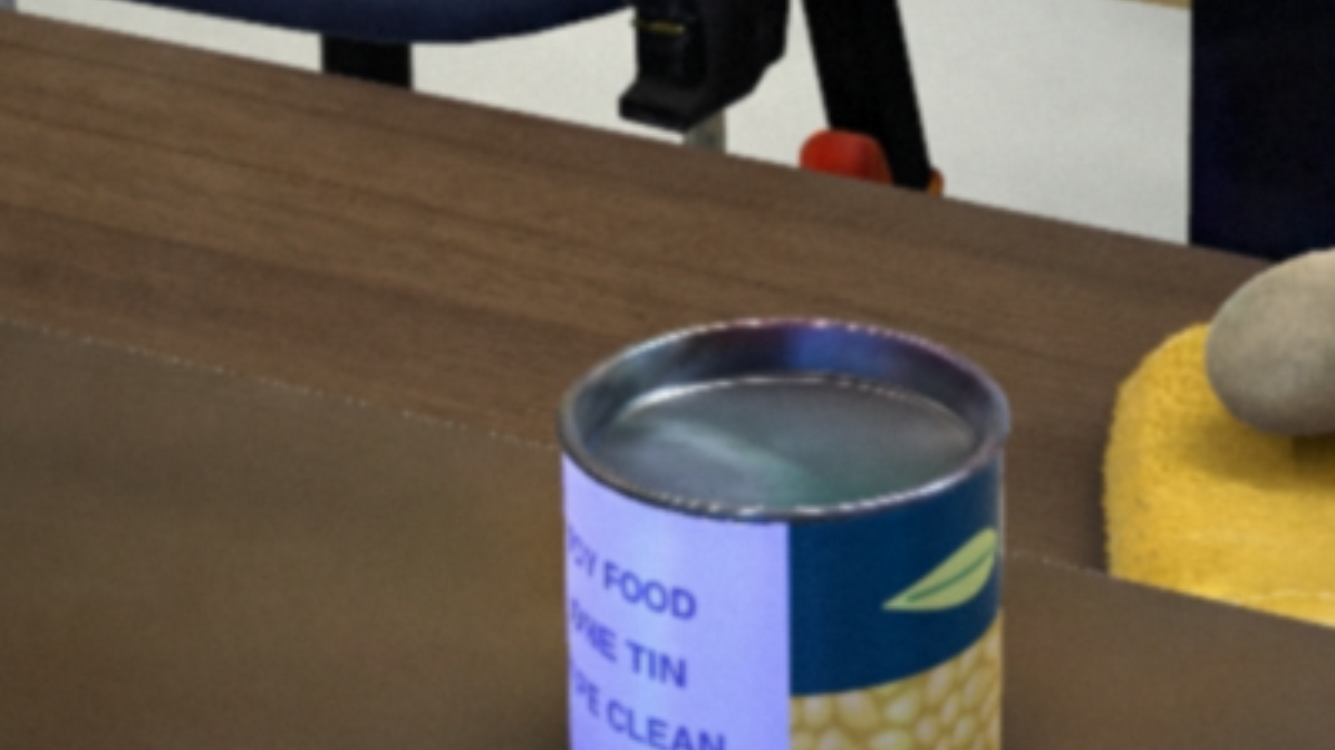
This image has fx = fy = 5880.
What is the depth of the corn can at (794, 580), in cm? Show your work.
Physical span: about 6.2 cm
Opposite edges: (565, 580), (999, 580)
Apparent span = 999 - 565 = 434 px
Depth = focal length * physical span / apparent span = 5880 * 6.2 / 434 = 84.0 cm
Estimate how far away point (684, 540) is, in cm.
81.9
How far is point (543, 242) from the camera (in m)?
1.364
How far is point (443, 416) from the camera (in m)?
1.277
